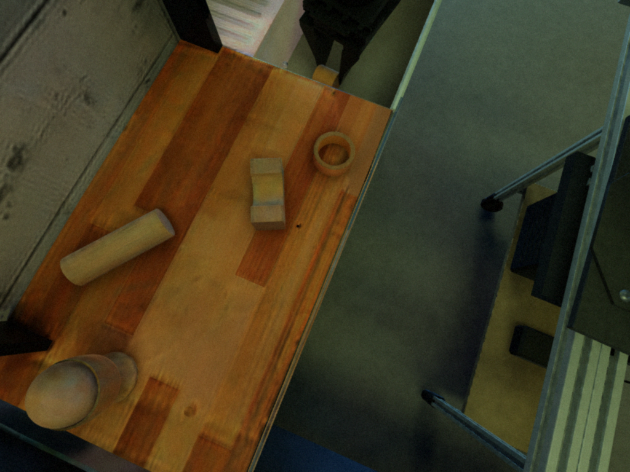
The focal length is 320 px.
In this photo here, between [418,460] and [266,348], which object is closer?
[266,348]

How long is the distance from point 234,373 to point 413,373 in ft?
2.094

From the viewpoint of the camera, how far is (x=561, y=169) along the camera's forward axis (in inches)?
36.37

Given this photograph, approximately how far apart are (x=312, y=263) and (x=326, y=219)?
4.6 cm

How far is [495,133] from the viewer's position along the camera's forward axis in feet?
3.100

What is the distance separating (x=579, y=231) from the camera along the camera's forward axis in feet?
0.888

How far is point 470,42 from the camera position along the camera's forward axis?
1.014 metres

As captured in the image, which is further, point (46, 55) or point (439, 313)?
point (439, 313)

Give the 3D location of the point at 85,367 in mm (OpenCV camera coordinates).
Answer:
(-161, 93, 225)

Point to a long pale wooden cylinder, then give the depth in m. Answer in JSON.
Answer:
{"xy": [141, 233], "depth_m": 0.277}

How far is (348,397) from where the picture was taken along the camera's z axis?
776 millimetres

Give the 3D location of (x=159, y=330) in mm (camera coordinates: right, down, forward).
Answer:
(-139, 85, 287)

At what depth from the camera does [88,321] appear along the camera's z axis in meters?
0.287

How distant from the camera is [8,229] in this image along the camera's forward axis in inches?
10.07

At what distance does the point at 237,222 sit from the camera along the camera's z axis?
0.311 metres

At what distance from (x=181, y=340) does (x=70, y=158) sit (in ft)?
0.620

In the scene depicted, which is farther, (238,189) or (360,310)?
(360,310)

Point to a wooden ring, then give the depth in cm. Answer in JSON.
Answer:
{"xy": [343, 138], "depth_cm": 31.6}

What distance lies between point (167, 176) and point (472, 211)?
2.673 feet

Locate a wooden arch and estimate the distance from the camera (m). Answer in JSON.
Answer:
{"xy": [264, 209], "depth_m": 0.283}
